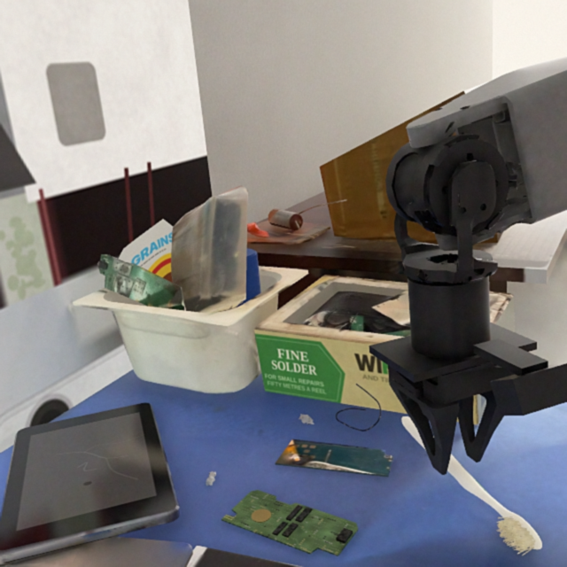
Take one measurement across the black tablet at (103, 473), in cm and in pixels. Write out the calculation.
Actual size ≈ 13.0 cm
Edges: (2, 498), (166, 458)
Apparent size = √((166 - 2)² + (498 - 458)²) = 169 px
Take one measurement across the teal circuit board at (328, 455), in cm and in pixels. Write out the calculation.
Actual size ≈ 9.5 cm
Edges: (283, 451), (392, 463)
Apparent size = √((392 - 283)² + (463 - 451)²) = 110 px
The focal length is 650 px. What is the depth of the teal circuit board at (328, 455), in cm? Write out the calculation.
Distance from the camera = focal length × actual size / apparent size = 650 × 9.5 / 110 = 56.1 cm
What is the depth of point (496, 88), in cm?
45.5
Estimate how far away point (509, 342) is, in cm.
47.5
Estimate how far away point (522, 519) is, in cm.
44.2
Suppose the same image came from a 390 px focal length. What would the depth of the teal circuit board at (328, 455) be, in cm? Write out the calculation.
Distance from the camera = focal length × actual size / apparent size = 390 × 9.5 / 110 = 33.7 cm
